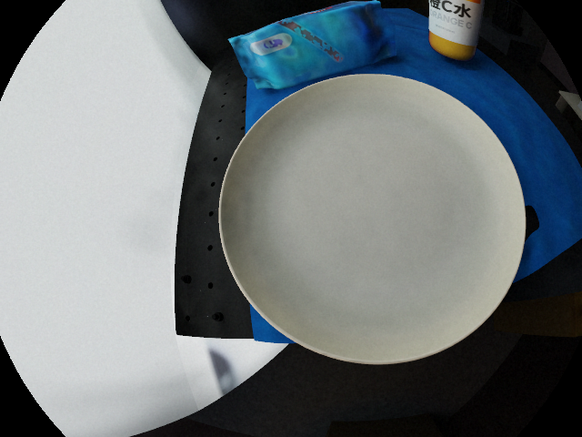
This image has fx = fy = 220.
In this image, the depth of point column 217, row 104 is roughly 24 cm.
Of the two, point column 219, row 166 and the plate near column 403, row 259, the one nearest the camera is the plate near column 403, row 259.
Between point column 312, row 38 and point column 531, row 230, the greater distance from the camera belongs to point column 312, row 38.
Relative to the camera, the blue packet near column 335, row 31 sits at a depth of 15 cm.
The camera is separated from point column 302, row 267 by 13 cm.
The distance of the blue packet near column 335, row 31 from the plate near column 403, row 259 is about 21 cm.
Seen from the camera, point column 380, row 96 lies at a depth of 15 cm.
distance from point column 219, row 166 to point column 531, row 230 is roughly 27 cm
